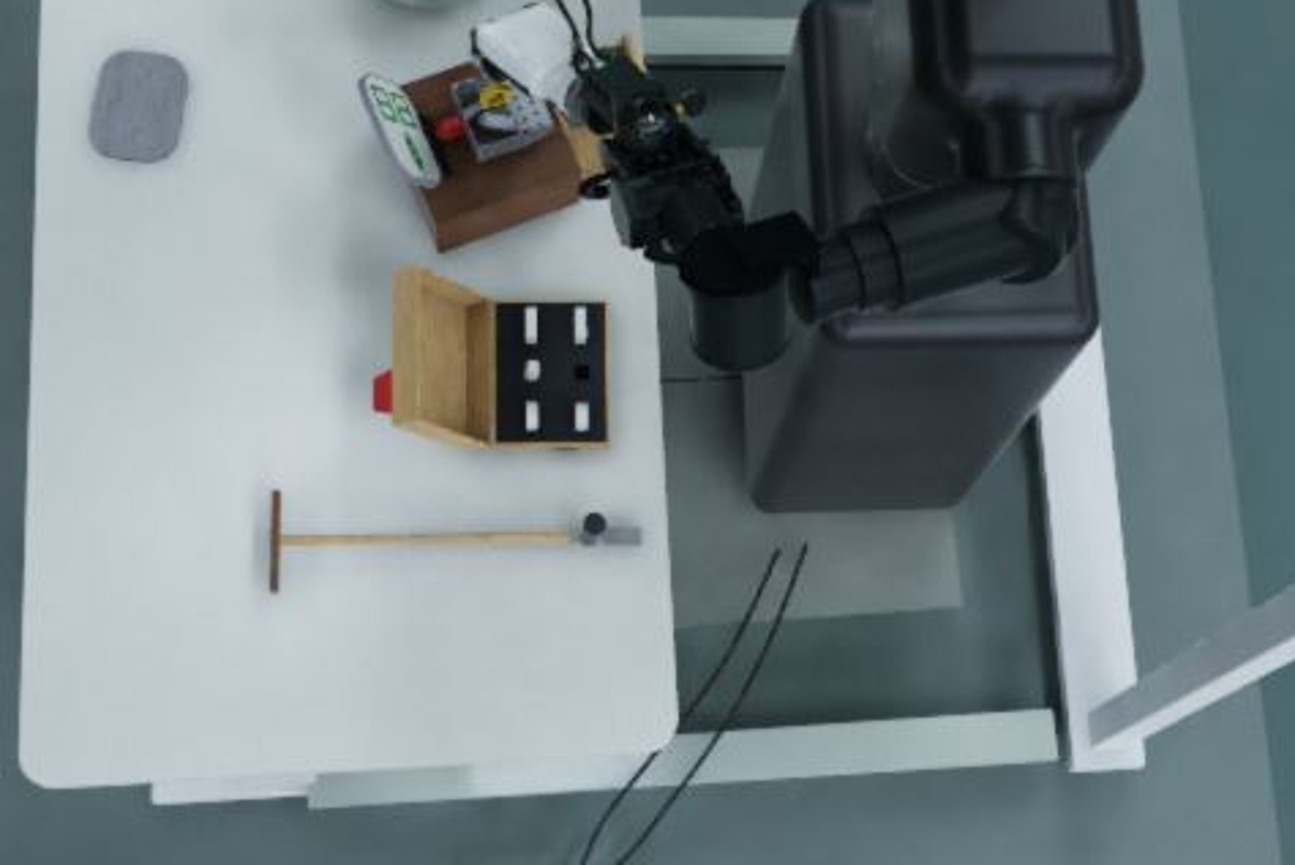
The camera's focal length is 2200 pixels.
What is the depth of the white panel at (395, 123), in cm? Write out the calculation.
Actual size ≈ 11.6 cm
Edges: (375, 76), (423, 185)
Size in the image = sqrt((423 - 375)^2 + (185 - 76)^2) = 119 px
Depth = focal length * actual size / size in the image = 2200 * 11.6 / 119 = 214.5 cm
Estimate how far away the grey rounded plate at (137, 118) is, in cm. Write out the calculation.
Actual size ≈ 8.6 cm
Edges: (95, 98), (182, 115)
Size in the image = sqrt((182 - 95)^2 + (115 - 98)^2) = 89 px
Depth = focal length * actual size / size in the image = 2200 * 8.6 / 89 = 212.6 cm
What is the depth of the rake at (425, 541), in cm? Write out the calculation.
Actual size ≈ 34.8 cm
Edges: (270, 541), (642, 541)
Size in the image = 642 - 270 = 372 px
Depth = focal length * actual size / size in the image = 2200 * 34.8 / 372 = 205.8 cm
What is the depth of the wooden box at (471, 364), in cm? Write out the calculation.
Actual size ≈ 22.2 cm
Edges: (393, 350), (610, 389)
Size in the image = sqrt((610 - 393)^2 + (389 - 350)^2) = 220 px
Depth = focal length * actual size / size in the image = 2200 * 22.2 / 220 = 222.0 cm
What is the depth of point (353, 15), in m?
2.259
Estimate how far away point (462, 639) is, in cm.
208.7
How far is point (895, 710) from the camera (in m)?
2.992
